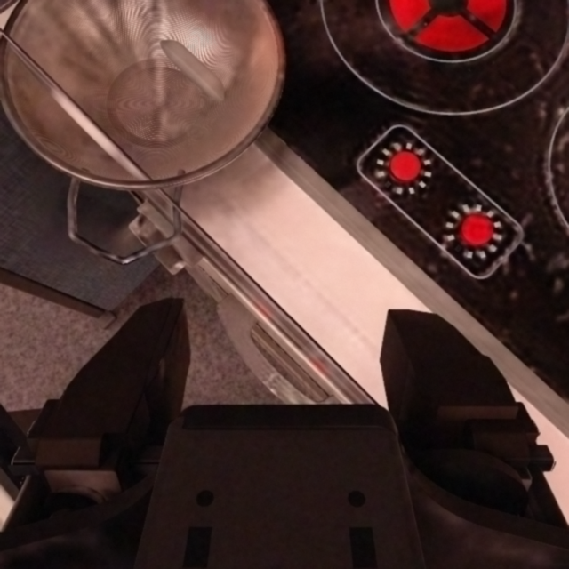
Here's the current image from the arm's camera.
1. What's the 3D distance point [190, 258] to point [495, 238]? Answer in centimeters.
14.0 cm
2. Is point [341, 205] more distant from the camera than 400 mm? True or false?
False
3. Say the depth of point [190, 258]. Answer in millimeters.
250 mm
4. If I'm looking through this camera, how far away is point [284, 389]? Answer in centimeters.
33.2 cm
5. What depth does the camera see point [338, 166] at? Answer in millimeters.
200 mm
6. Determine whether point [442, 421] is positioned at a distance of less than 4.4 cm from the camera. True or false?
False
